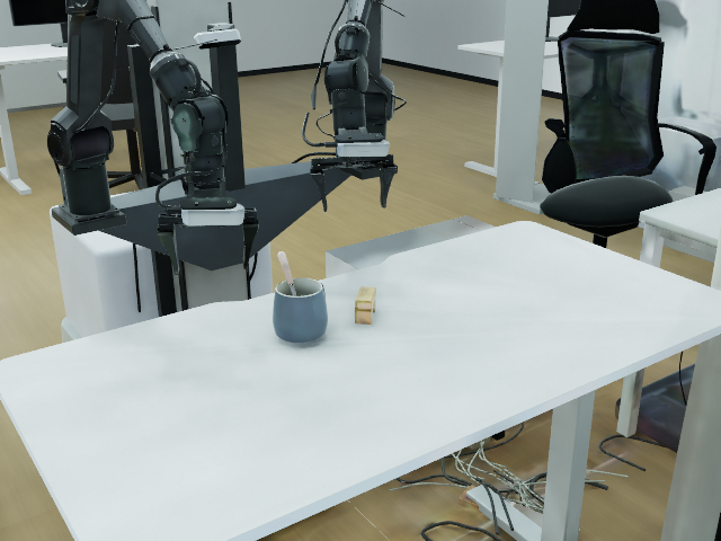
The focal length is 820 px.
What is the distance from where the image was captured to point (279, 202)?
5.767 feet

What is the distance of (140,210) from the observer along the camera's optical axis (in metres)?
1.571

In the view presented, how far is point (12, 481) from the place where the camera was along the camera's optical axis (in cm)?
222.9

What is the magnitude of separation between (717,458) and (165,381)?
1.102m

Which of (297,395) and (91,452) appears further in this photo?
(297,395)

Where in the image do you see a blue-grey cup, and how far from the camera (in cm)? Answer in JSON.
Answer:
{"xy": [290, 325], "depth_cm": 133.5}

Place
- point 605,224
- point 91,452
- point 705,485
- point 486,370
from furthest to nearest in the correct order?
1. point 605,224
2. point 705,485
3. point 486,370
4. point 91,452

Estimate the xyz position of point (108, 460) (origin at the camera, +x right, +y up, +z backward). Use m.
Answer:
(-0.328, -0.247, -1.067)

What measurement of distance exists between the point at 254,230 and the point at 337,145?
228 millimetres

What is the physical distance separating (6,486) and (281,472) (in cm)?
148.8

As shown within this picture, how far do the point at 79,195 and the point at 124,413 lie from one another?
1.404 feet

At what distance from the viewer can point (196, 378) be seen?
1.260 m

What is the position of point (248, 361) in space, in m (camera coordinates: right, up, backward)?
(-0.179, -0.145, -1.308)

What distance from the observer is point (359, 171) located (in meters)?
1.733

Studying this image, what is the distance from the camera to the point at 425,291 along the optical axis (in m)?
1.552

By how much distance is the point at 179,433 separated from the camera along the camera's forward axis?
112.2 centimetres

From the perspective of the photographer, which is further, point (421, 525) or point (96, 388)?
point (421, 525)

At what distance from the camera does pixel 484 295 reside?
5.021ft
